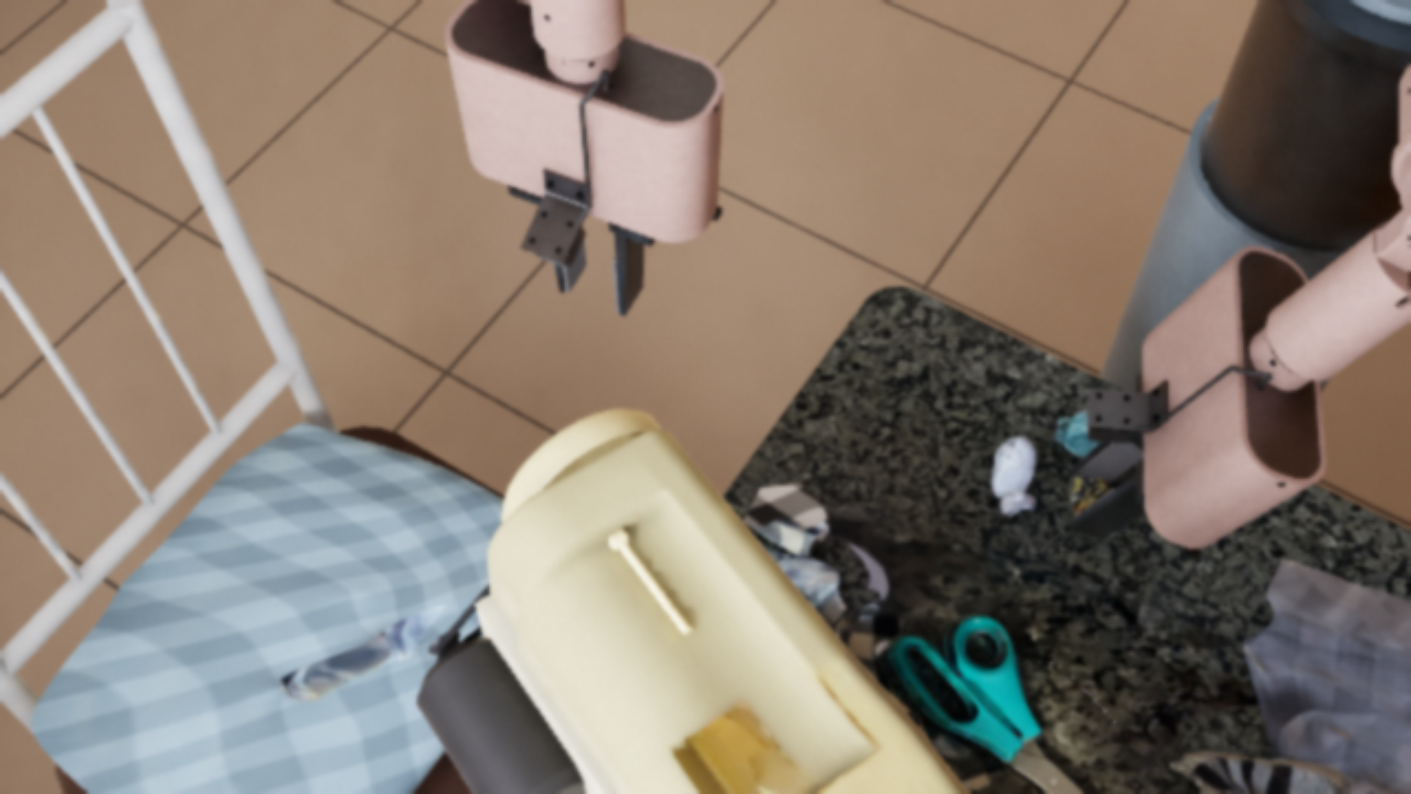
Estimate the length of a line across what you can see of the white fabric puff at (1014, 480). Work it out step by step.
Actual size ~ 5.2 cm
Edges: (1014, 436), (1014, 513)
Apparent size = 513 - 436 = 77 px
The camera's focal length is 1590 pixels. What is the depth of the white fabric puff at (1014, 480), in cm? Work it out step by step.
Depth = focal length * actual size / apparent size = 1590 * 5.2 / 77 = 107.4 cm
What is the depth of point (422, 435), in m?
1.982
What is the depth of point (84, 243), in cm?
214.8
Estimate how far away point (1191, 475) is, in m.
0.873
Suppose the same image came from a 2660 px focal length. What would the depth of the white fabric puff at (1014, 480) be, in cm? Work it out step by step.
Depth = focal length * actual size / apparent size = 2660 * 5.2 / 77 = 179.6 cm
